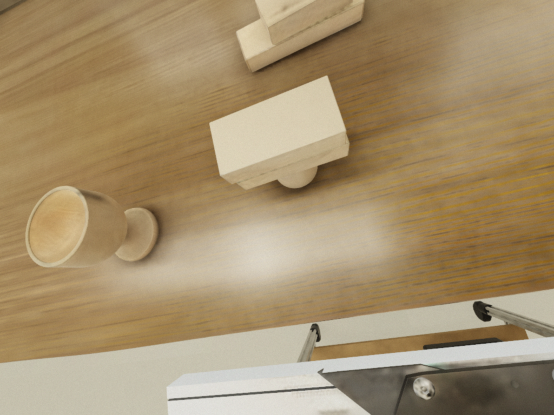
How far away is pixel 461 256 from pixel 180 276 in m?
0.18

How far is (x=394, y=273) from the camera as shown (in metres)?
0.14

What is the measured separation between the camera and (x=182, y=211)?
0.18 m

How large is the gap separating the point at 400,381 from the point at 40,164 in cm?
34.7

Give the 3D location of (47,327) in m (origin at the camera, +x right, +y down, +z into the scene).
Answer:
(-0.185, 0.097, 0.193)

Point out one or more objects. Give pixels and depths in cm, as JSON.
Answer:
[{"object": "wooden cup", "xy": [81, 216], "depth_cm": 16.1}, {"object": "long wooden block", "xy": [253, 52], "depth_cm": 17.8}]

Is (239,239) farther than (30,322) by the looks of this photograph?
No

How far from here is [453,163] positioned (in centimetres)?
14.3

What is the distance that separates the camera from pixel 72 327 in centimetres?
18.7

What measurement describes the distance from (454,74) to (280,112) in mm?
126

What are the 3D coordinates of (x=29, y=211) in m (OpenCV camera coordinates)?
(-0.232, 0.004, 0.225)

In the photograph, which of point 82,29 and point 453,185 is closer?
point 453,185

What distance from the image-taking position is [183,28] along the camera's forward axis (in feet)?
0.73

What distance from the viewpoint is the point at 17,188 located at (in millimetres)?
235

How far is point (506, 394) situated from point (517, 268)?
0.209 ft

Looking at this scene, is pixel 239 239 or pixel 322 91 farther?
pixel 239 239

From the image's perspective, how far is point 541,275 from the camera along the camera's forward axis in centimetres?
12.2

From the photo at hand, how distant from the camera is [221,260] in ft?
0.55
